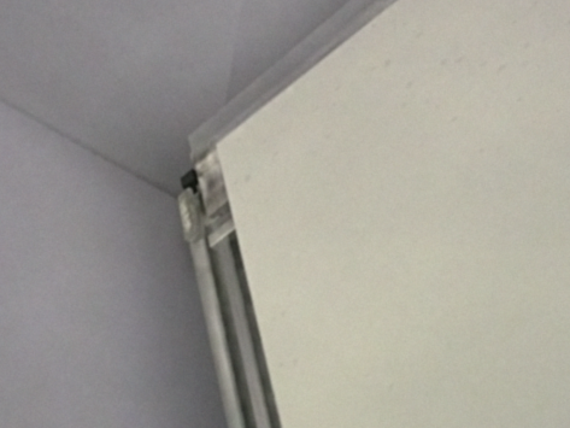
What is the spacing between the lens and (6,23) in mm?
845

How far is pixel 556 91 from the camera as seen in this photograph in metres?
0.735

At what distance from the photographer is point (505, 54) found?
2.530 ft

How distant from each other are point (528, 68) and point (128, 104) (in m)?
0.291

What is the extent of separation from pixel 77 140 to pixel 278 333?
0.735ft

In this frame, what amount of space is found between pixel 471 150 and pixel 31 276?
0.265 m

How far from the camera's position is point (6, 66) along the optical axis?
87.1 centimetres

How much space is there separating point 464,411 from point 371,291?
0.104m

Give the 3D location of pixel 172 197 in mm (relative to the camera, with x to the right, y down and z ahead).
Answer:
(-83, -13, 1006)

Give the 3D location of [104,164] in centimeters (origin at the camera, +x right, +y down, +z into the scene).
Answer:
(-12.5, -3.4, 93.6)

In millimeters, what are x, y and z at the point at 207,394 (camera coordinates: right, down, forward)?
(-49, 115, 863)

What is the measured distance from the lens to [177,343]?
872mm

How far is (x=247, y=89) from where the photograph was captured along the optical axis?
0.927 meters

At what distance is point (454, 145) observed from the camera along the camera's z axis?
2.527 ft

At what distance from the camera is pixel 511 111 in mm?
751

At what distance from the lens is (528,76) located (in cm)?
75.3

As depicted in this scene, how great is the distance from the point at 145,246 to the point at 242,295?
0.086m
